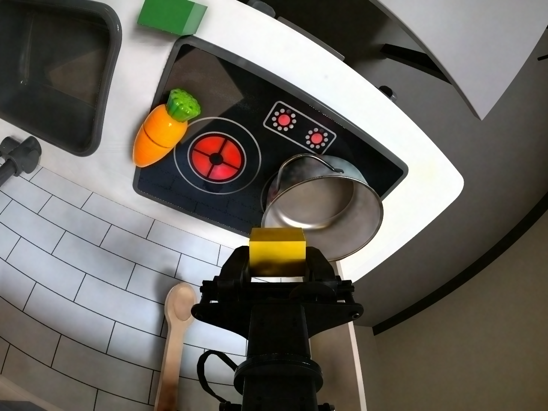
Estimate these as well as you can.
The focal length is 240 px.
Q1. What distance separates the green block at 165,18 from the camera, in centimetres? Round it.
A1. Around 12 centimetres.

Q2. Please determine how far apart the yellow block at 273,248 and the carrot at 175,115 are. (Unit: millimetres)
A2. Around 128 millimetres.

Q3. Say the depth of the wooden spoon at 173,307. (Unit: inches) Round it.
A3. Around 8 inches.

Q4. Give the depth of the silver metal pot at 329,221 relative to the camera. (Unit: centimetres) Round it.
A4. Around 30 centimetres.

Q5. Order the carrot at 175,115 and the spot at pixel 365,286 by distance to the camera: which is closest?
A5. The carrot at 175,115.

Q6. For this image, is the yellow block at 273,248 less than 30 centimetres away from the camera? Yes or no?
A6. Yes.

